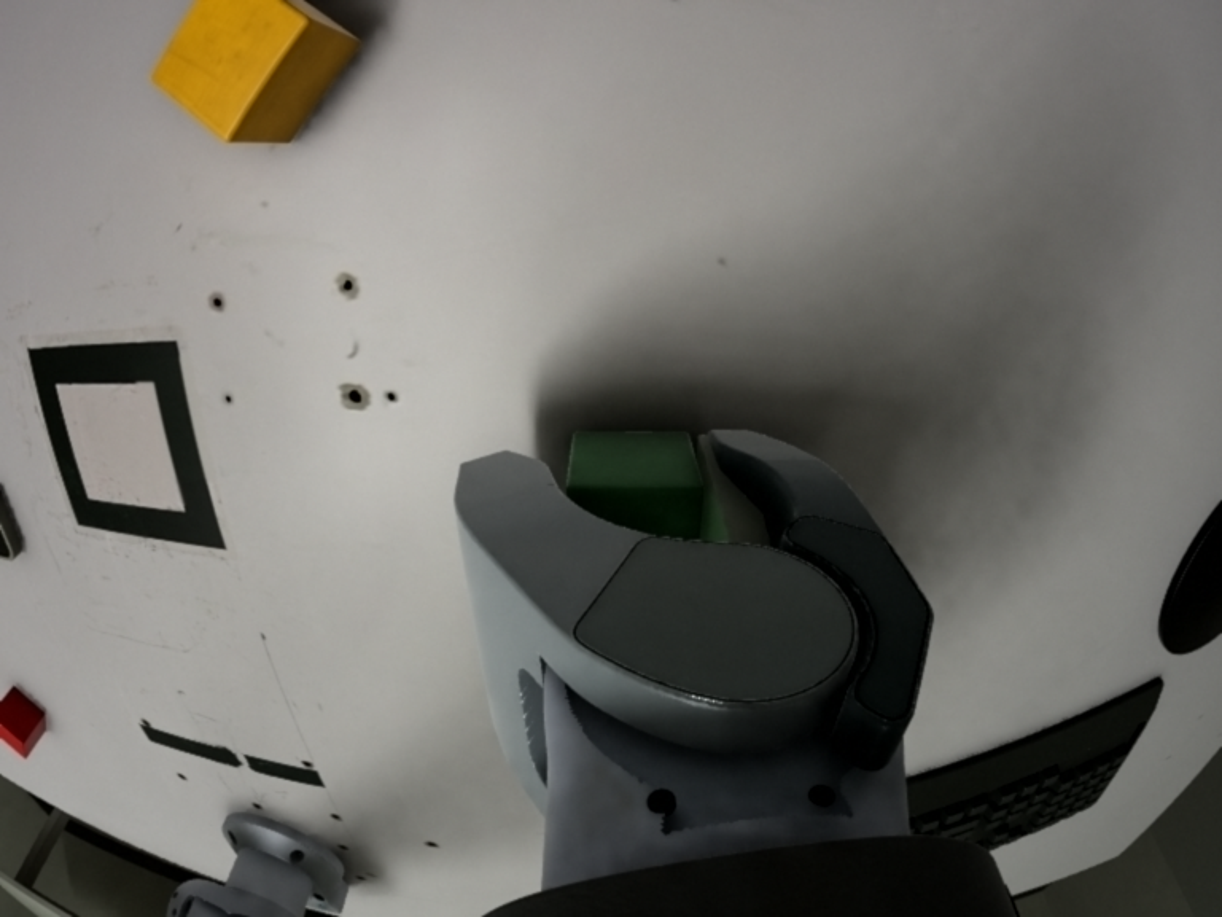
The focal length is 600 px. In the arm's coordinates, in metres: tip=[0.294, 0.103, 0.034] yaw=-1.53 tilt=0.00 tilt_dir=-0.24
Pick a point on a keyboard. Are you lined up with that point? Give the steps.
Keyboard: at (1049, 795)
Spot straight below the gripper: (649, 487)
Offset right in the image ≈ 0.327 m
Offset up in the image ≈ -0.278 m
Image right, in the arm's axes = (cos(yaw), sin(yaw)) = (cos(-1.53), sin(-1.53)) = (0.041, -0.999)
Image up, in the arm's axes = (-sin(yaw), cos(yaw)) = (0.999, 0.041)
Move = offset right × image right + offset up × image up = 0.327 × (0.041, -0.999) + (-0.278) × (0.999, 0.041) = (-0.264, -0.338) m
Target = tip + move = (0.294, 0.103) + (-0.264, -0.338) = (0.030, -0.235) m
Length of the move = √((-0.264)² + (-0.338)²) = 0.429 m
Lined up (within 0.02 m)? 0.429 ≥ 0.02, so no
